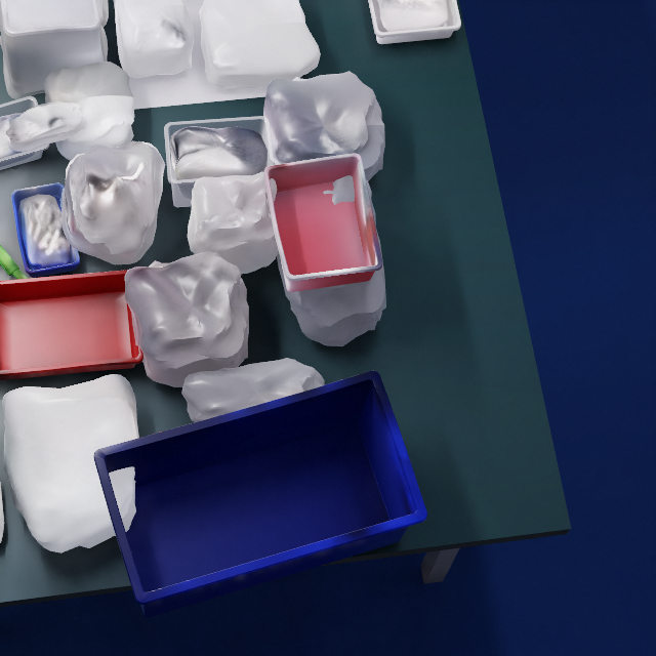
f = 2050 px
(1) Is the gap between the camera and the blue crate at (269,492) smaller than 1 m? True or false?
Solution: false
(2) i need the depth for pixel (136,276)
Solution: 3.44 m
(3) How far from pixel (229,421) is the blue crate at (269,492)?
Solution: 0.20 m
